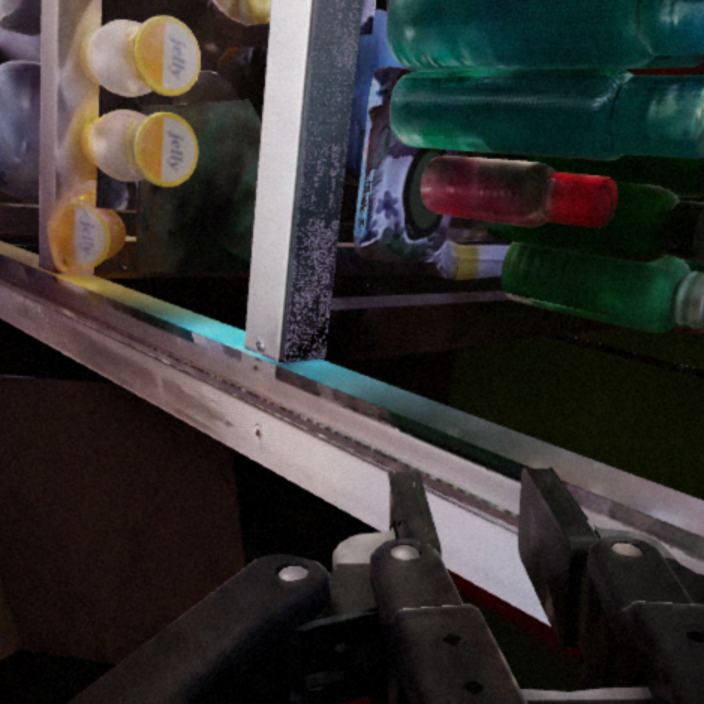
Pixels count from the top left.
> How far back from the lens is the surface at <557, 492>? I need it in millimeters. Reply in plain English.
Around 150 millimeters.
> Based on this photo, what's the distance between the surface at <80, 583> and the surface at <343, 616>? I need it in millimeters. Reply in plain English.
Just about 491 millimeters.
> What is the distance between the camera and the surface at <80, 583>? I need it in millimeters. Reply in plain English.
Estimated at 543 millimeters.
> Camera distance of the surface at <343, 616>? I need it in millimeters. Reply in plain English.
Looks like 113 millimeters.
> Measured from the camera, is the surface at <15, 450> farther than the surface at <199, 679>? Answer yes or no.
Yes.
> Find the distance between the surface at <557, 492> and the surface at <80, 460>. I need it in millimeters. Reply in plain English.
Close to 417 millimeters.
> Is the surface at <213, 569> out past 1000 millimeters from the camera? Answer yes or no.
No.
